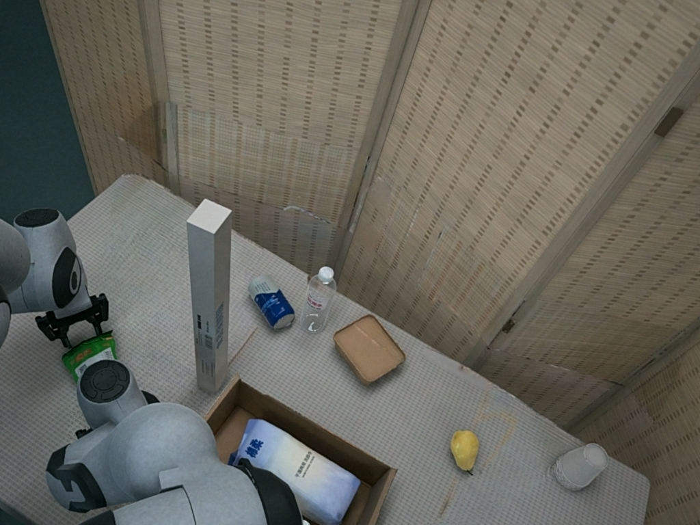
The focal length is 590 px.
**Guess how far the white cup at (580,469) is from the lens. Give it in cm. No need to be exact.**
120 centimeters

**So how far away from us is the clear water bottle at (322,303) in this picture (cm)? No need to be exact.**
126 centimeters

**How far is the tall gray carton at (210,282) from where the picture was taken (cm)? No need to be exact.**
91 centimeters

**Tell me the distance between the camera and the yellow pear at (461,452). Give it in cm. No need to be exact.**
121 centimeters

